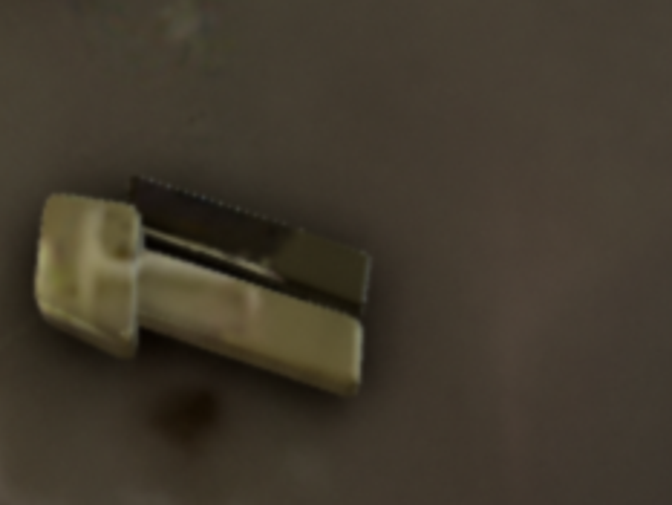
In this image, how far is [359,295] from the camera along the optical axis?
43.6cm

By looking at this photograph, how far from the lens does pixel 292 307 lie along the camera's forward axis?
17.03 inches

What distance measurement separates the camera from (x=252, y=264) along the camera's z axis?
43.8cm

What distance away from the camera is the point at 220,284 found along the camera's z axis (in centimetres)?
43.4

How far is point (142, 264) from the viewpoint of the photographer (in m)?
0.435

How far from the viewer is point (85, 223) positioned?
0.434m

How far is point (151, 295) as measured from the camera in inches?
17.03
